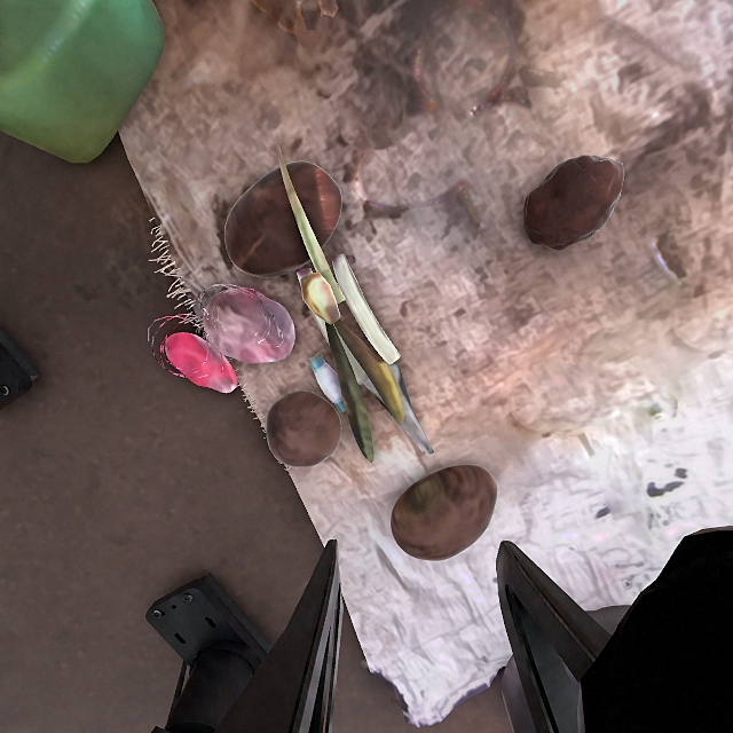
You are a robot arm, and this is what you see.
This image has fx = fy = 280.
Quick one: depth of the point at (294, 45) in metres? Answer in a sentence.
The camera is 0.209 m from the point at (294, 45).
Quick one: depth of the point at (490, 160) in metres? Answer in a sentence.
The camera is 0.223 m from the point at (490, 160).
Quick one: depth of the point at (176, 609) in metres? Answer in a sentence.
The camera is 0.284 m from the point at (176, 609).
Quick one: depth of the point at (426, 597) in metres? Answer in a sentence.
The camera is 0.306 m from the point at (426, 597).
